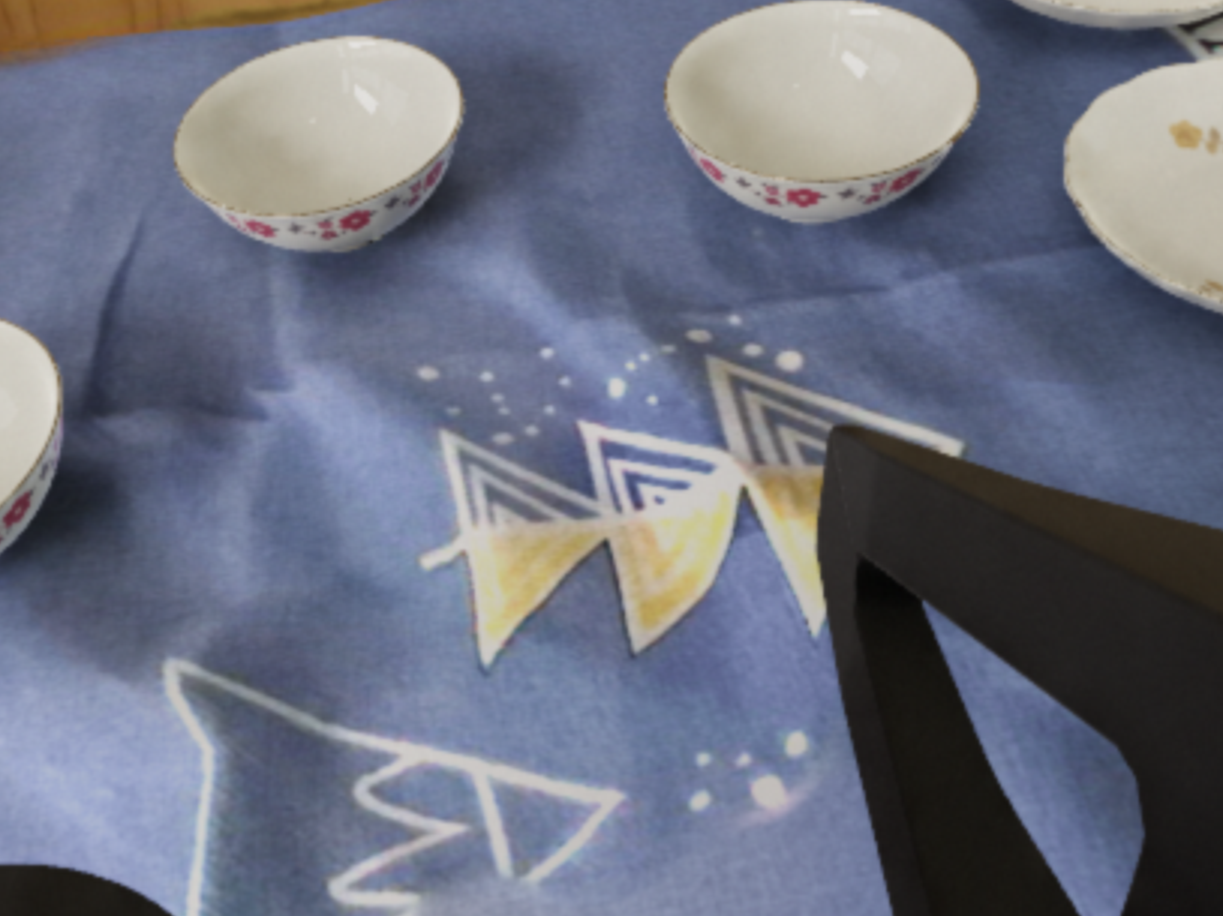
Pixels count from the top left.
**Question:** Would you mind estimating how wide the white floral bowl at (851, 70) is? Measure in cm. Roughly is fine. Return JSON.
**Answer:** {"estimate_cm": 9}

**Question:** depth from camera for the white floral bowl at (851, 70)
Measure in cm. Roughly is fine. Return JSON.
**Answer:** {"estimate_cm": 41}

